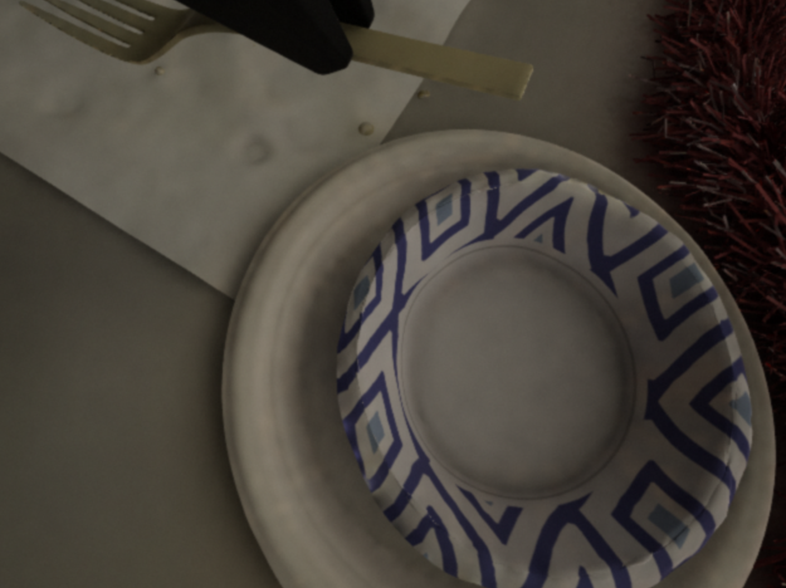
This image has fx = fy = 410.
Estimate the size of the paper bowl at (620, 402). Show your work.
Actual size ≈ 14.5 cm
Opposite edges: (347, 310), (744, 469)
Size in pixels = √((744 - 347)² + (469 - 310)²) = 428 px
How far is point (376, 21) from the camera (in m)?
0.239
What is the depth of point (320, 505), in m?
0.151
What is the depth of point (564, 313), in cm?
18.8
